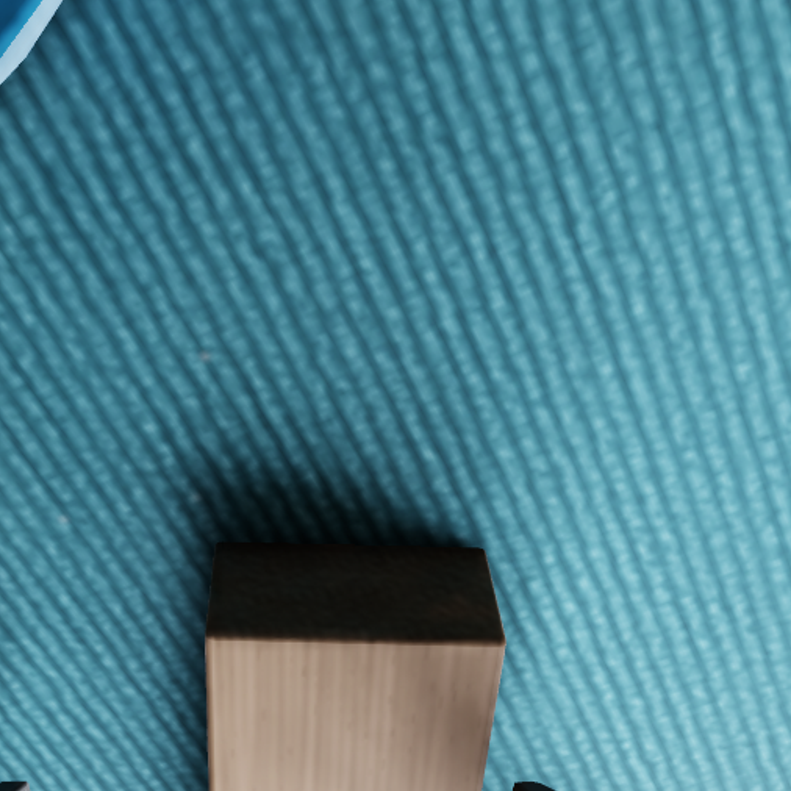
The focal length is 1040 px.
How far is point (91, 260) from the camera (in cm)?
9.0
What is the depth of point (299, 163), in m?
0.085
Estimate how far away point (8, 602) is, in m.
0.108
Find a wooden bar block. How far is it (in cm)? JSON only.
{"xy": [314, 693], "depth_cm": 9.6}
